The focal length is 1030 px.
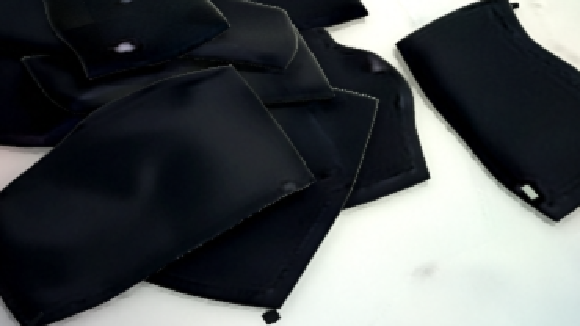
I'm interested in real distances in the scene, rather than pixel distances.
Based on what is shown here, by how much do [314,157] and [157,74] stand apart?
14.5cm

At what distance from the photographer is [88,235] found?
2.423 feet

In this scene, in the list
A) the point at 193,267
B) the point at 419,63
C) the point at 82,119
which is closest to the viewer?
the point at 193,267

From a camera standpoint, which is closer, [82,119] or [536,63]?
[82,119]

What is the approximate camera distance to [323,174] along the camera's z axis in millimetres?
778

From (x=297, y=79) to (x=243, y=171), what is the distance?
0.109m

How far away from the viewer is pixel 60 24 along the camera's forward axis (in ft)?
2.760

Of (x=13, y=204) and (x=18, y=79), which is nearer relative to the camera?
(x=13, y=204)

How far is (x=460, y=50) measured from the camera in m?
0.886

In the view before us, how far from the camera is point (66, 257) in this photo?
729 mm

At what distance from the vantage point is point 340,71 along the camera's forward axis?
86.3cm

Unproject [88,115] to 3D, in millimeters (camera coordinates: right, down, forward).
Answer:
(-156, -37, 808)

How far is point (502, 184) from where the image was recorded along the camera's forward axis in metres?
0.803

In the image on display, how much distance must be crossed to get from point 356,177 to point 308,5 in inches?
7.78

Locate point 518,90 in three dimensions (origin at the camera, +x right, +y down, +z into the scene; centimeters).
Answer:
(19.1, -6.1, 85.8)

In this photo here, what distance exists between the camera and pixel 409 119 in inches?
32.77

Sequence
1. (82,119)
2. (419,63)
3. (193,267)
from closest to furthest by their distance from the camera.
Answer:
(193,267) < (82,119) < (419,63)

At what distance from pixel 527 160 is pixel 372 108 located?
0.129 m

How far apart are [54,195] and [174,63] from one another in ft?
0.494

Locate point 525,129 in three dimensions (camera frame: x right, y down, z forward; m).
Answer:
(0.191, -0.027, 0.831)

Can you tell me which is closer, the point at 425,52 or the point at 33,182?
the point at 33,182

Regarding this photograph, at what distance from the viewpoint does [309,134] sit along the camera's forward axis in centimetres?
80.3
